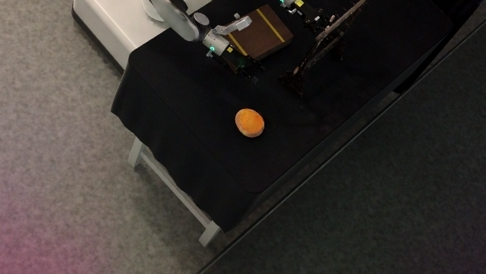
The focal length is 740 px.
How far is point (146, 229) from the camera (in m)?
3.01
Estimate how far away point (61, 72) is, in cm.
321.8
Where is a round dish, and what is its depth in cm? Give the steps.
Position in the image: (246, 118)
Opposite edges: (235, 122), (264, 122)
Span in pixels = 264 − 235 = 29 px
True span ≈ 9.9 cm
Distance from the camera = focal length × true span / span in pixels = 740 × 9.9 / 29 = 252.6 cm
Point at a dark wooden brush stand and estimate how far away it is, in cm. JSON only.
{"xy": [295, 78], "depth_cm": 253.1}
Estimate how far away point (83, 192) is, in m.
3.00
